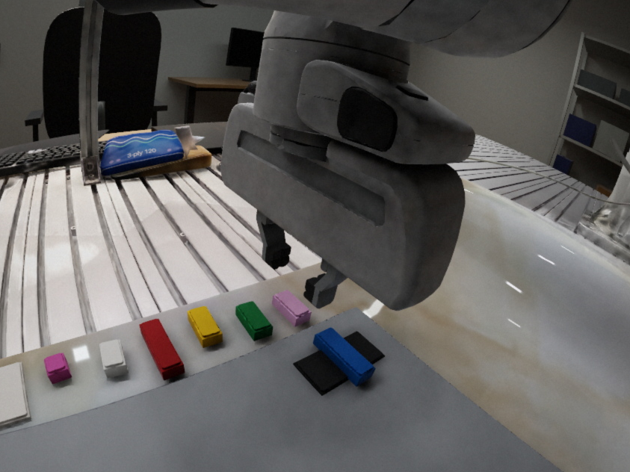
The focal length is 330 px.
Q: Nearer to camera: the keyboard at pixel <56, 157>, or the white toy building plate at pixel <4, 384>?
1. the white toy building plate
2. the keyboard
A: 1
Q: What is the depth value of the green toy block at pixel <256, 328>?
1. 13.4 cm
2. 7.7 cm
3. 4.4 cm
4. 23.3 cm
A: 4
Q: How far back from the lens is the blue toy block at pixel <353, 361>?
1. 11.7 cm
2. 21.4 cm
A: 2
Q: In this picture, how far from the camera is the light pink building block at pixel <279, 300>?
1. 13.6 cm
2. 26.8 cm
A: 2
